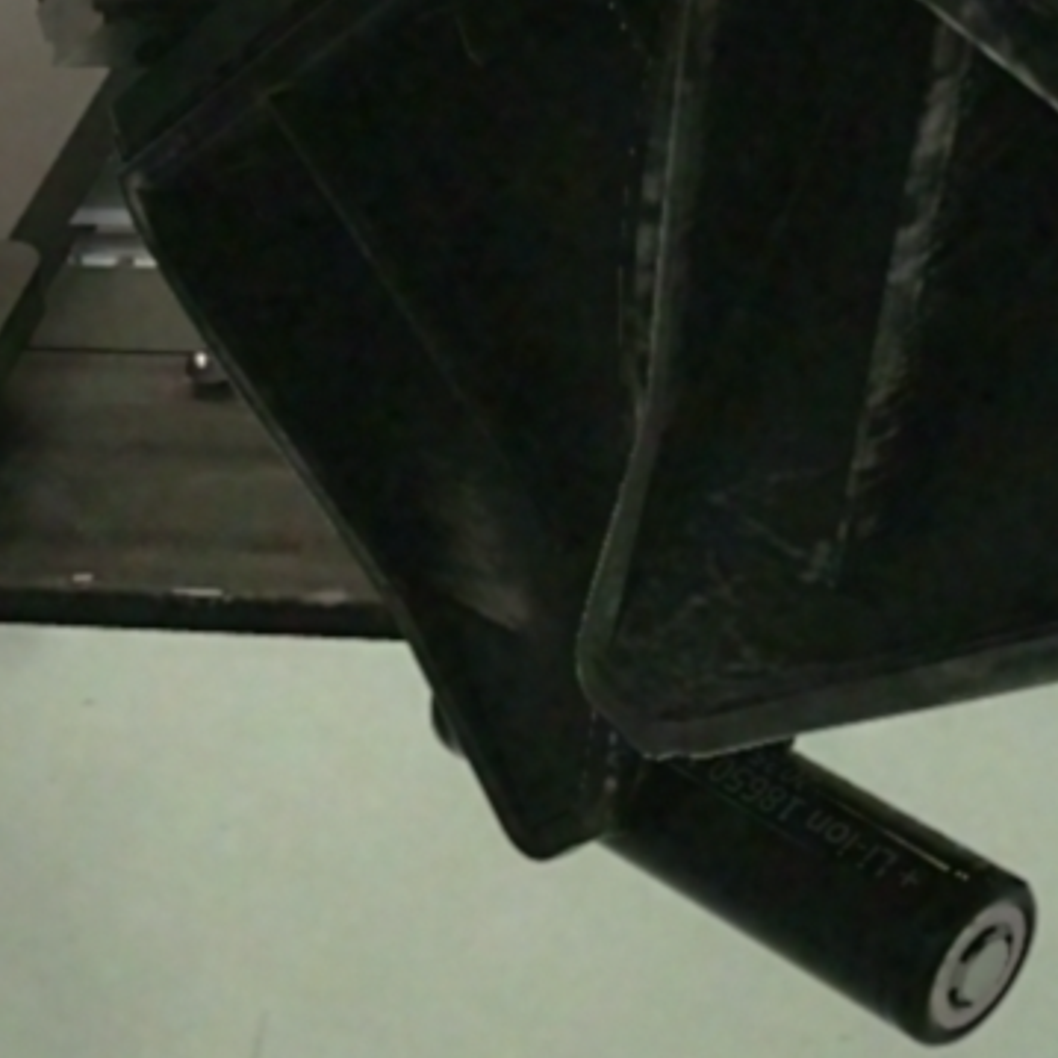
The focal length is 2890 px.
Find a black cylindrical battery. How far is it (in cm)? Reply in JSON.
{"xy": [758, 841], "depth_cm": 27.6}
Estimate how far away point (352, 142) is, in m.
0.274
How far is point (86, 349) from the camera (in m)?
0.558
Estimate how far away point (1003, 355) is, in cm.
20.4
